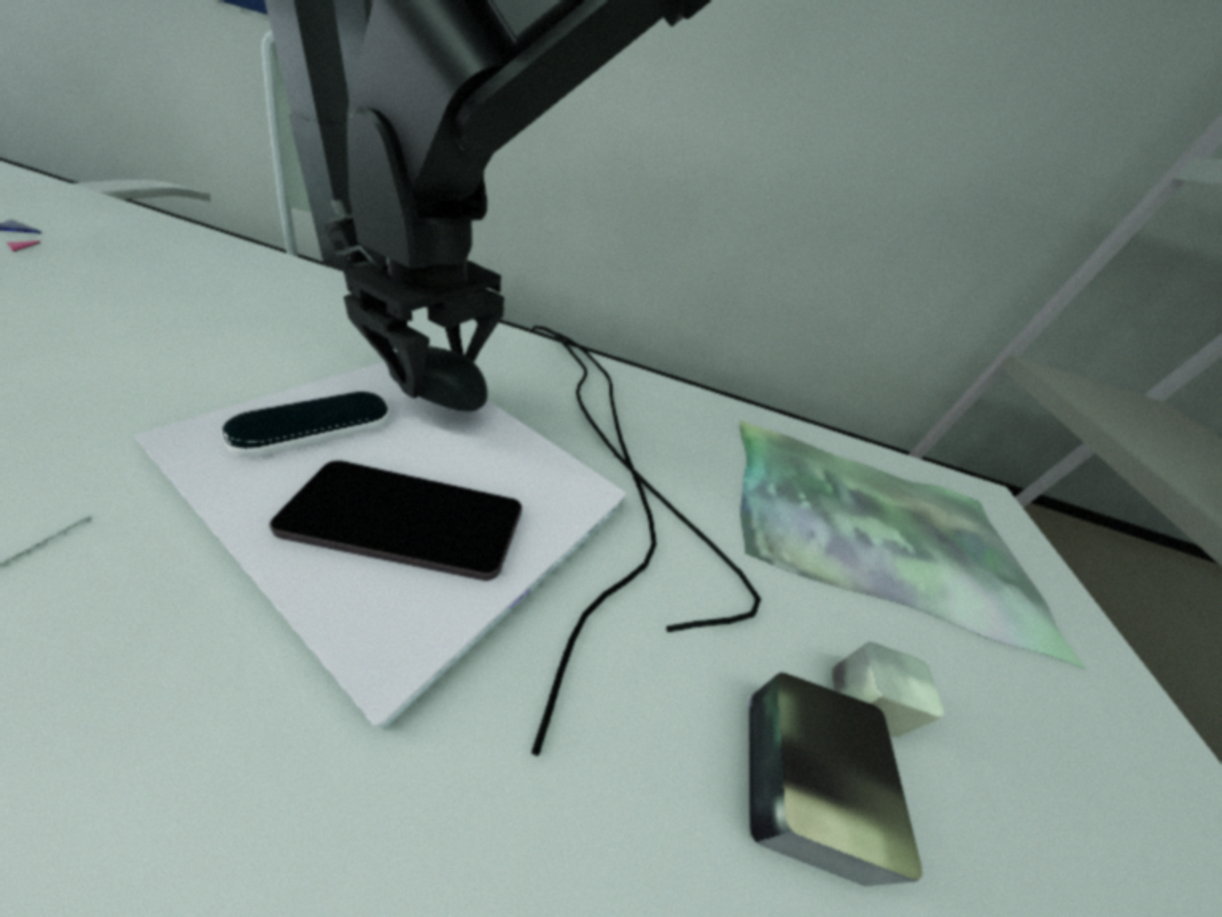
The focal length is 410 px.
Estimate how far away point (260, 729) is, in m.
0.219
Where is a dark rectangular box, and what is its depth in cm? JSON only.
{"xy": [807, 804], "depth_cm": 20.6}
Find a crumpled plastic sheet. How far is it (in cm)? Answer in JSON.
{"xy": [893, 561], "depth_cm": 40.5}
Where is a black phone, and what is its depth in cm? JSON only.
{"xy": [404, 529], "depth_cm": 29.4}
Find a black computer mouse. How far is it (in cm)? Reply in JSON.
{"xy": [468, 382], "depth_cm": 36.7}
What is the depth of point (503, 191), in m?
1.768
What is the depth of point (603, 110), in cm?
151.6
